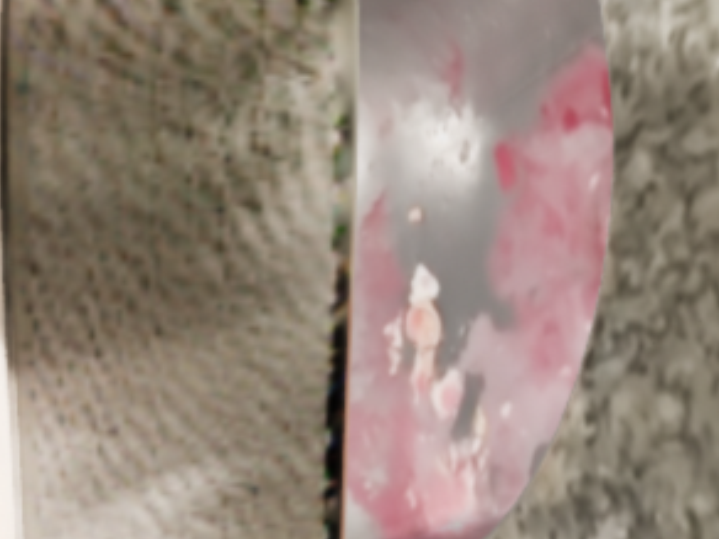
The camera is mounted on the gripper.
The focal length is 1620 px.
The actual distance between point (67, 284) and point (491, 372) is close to 654 millimeters.
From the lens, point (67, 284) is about 94 millimeters away.
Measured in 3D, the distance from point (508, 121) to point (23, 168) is 657 millimeters.
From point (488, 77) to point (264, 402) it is 659 millimeters.
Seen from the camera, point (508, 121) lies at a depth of 741 millimeters.
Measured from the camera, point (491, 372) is 743 millimeters away.
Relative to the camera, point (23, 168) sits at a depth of 92 millimeters.
